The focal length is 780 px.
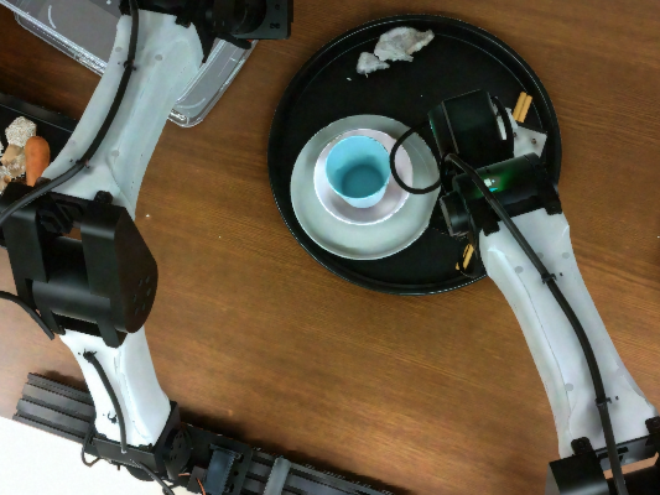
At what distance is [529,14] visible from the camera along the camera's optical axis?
100.6 cm

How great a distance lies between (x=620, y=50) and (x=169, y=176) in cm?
59.9

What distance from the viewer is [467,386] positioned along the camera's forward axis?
3.054 feet

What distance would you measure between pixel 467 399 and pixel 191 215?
41.6 centimetres

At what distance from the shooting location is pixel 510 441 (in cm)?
91.4

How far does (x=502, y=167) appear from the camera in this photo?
1.983ft

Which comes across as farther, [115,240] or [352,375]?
[352,375]

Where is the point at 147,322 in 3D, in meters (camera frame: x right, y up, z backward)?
(-0.231, -0.095, -0.989)

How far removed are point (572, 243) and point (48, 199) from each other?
0.62 m

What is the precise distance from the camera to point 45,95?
3.483 feet

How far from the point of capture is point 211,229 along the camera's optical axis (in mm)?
1001

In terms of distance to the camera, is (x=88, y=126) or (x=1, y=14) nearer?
(x=88, y=126)

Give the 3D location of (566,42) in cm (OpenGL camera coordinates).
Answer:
(30.1, 26.1, -99.4)

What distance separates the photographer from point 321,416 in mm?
944

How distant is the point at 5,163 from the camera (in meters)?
1.03

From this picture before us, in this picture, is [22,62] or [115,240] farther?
[22,62]

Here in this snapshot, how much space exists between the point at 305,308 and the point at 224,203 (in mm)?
173
